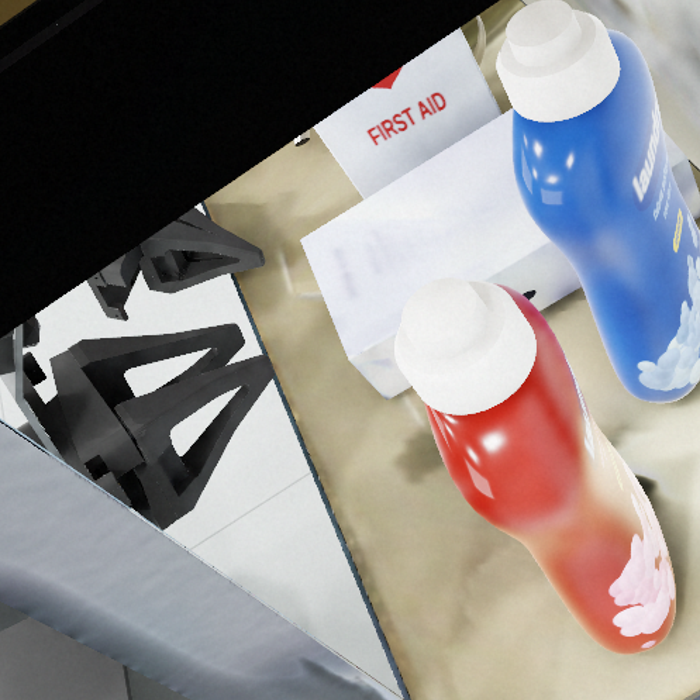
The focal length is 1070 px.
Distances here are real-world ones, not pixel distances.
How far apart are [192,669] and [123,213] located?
167 mm

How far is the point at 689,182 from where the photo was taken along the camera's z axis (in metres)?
0.59

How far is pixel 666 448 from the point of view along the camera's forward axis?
0.55 m

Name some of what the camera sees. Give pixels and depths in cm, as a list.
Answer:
- red softener bottle (580, 490): 38.3 cm
- blue softener bottle (624, 207): 43.9 cm

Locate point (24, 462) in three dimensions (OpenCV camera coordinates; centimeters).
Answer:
(-7.1, 2.4, 23.7)

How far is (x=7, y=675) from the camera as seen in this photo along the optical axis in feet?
3.63

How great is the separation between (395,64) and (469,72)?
1.571 feet

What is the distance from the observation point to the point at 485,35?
0.75m

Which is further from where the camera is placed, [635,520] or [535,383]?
[635,520]

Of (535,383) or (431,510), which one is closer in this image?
(535,383)

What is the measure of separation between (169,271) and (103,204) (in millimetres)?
534

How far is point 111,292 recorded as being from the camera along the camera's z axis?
71.7cm

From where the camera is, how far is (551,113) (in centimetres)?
42.2

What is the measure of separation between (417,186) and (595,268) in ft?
0.66

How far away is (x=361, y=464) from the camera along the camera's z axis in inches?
24.88

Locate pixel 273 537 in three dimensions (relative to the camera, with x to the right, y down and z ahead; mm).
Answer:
(-94, 232, 1343)

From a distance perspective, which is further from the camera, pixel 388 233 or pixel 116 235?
pixel 388 233

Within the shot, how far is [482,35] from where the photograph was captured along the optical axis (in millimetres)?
745
